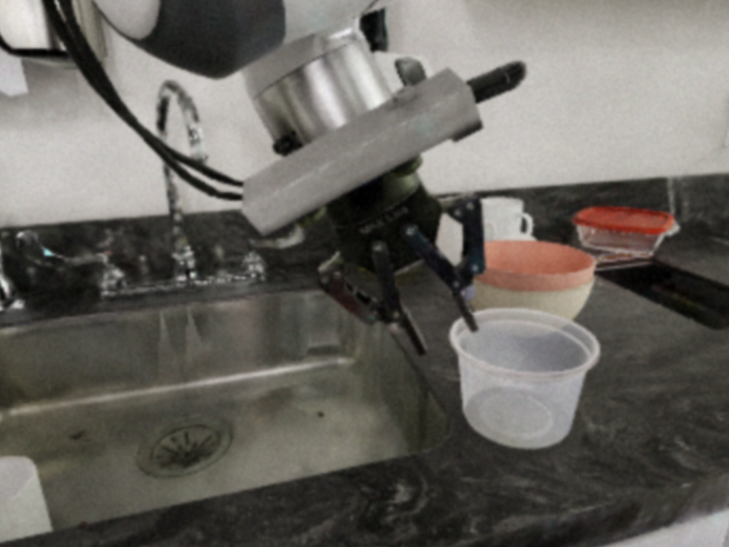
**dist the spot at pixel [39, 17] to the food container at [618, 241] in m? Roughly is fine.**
Somewhere around 0.87 m.

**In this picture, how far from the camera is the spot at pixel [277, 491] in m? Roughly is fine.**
Roughly 0.35 m.

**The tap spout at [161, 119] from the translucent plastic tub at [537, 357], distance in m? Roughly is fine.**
About 0.56 m, straight-line.

